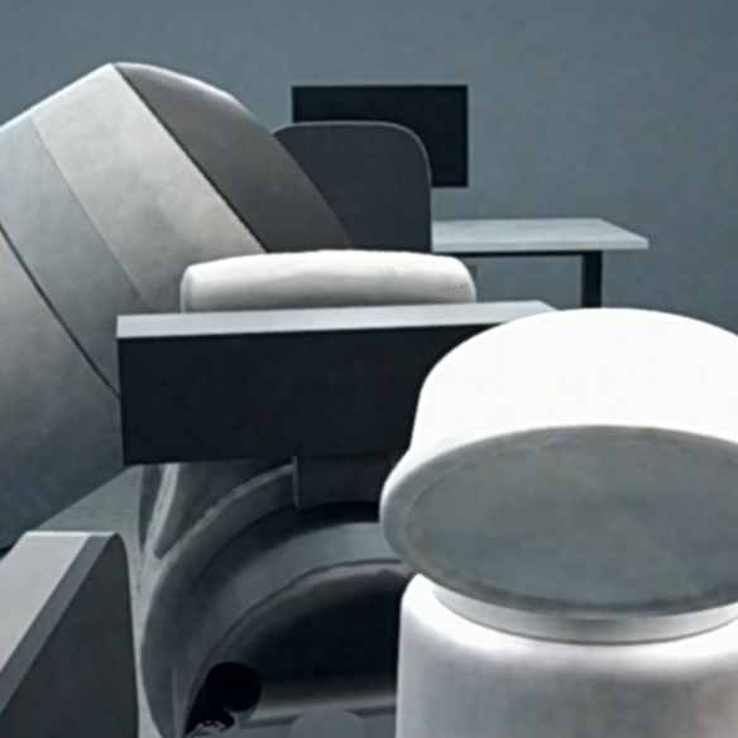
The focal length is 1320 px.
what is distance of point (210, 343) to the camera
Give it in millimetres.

Roughly 251 mm

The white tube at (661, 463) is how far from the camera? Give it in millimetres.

Roughly 83 mm

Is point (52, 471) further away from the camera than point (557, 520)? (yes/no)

Yes

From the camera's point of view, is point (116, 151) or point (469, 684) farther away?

Point (116, 151)

